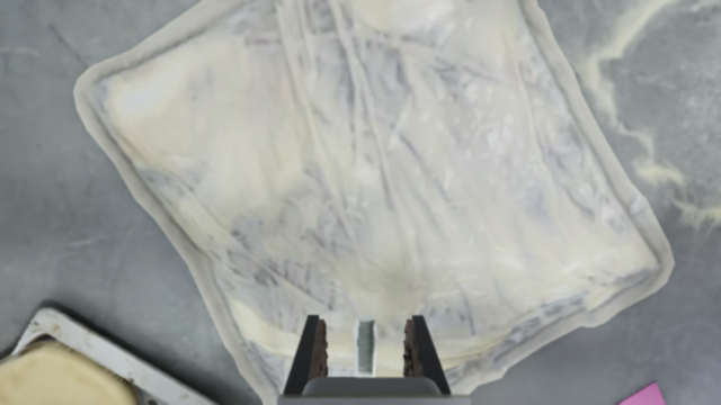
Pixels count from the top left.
In 3D, how far are the fingertips from the long white utensil located at x=363, y=344? -> About 1.4 cm.
In 3D, how far are the fingertips from the silver baking tray located at x=158, y=384? -> About 20.1 cm.
In 3D, how far are the fingertips from the point at x=118, y=266? -> About 21.4 cm.
In 3D, how far are the fingertips from the point at x=582, y=46? -> About 23.9 cm.
In 3D, how far are the fingertips from the point at x=623, y=314? -> About 22.8 cm.
